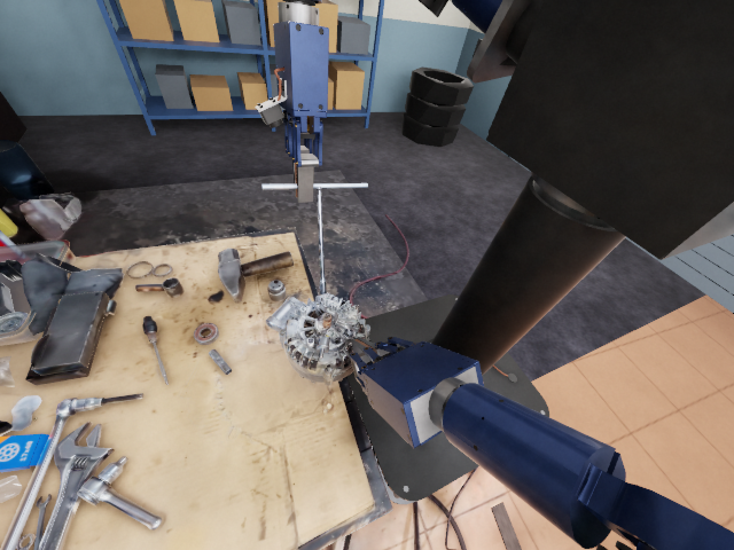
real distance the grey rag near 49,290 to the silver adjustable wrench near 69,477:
0.306m.
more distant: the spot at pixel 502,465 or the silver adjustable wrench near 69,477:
The silver adjustable wrench near 69,477.
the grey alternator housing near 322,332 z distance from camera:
0.421m.
